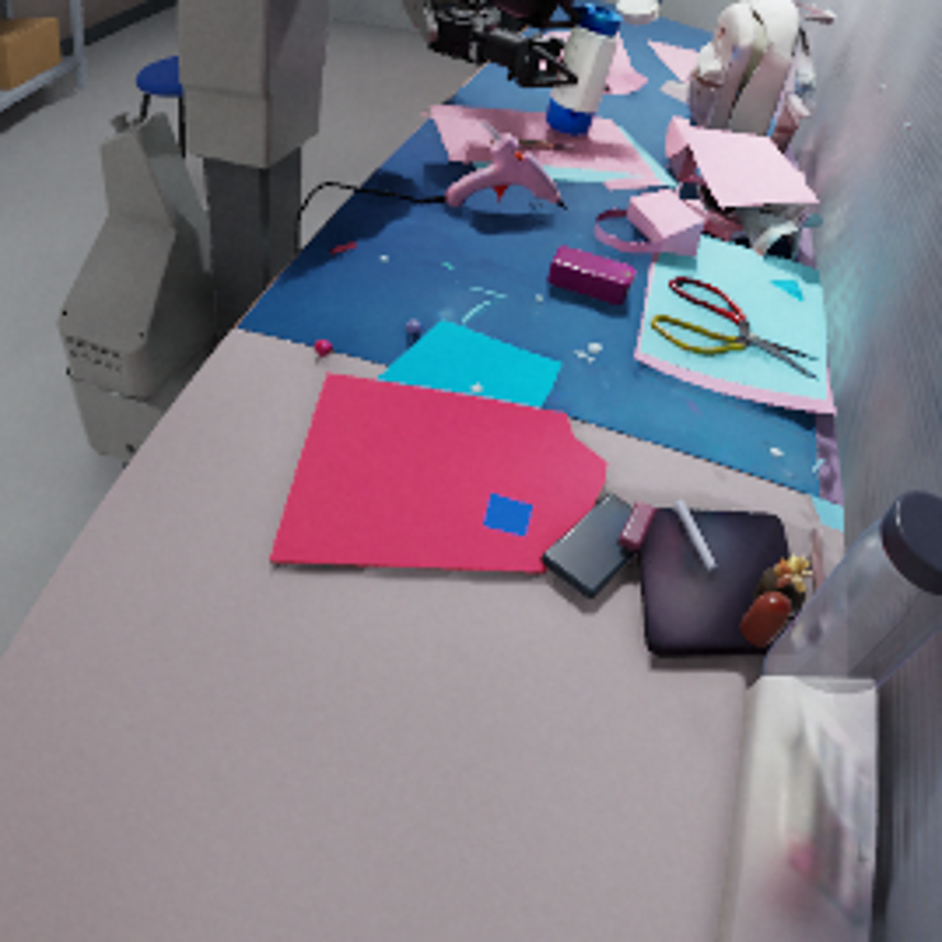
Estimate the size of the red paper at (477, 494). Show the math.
Actual size ≈ 22.8 cm
Opposite edges: (298, 466), (587, 512)
Size in the image = √((587 − 298)² + (512 − 466)²) = 293 px
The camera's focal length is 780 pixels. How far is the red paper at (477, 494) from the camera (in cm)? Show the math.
Depth = focal length × actual size ÷ size in the image = 780 × 22.8 ÷ 293 = 60.7 cm
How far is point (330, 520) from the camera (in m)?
0.558
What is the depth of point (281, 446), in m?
0.600
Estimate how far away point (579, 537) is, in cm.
58.3
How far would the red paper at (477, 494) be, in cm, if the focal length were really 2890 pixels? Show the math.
Depth = focal length × actual size ÷ size in the image = 2890 × 22.8 ÷ 293 = 224.9 cm
